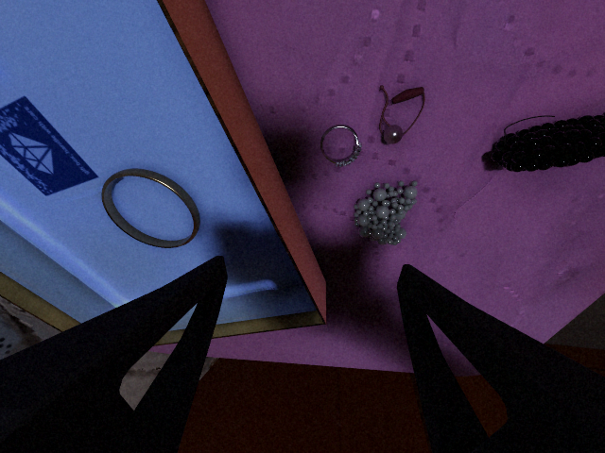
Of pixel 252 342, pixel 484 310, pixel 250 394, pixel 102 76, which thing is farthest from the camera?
pixel 250 394

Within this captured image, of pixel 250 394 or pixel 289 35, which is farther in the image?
pixel 250 394

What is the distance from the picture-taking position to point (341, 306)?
9.55 inches

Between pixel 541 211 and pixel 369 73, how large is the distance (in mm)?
147

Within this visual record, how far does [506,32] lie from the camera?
0.359 ft

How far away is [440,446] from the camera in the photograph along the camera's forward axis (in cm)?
7.6

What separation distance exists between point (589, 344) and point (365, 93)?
6.449ft

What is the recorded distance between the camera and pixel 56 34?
11.9 centimetres

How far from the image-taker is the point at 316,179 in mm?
160

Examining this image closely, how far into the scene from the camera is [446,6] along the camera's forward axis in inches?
4.15

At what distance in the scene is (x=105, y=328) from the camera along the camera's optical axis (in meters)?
0.06

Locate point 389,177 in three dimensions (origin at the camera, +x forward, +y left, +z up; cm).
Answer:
(15.6, -5.5, 3.1)

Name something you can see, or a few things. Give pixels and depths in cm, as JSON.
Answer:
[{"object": "ball charm", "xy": [392, 131], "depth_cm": 13.0}, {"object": "black bead bracelet", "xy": [512, 152], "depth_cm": 12.7}, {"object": "gold bangle", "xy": [163, 181], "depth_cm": 15.8}]

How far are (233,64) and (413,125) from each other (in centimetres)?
10.0

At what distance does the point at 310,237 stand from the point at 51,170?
0.18m

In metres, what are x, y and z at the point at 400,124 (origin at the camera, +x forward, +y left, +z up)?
(0.136, -0.054, 0.056)

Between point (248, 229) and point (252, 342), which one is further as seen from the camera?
point (252, 342)

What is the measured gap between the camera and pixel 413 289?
0.312 feet
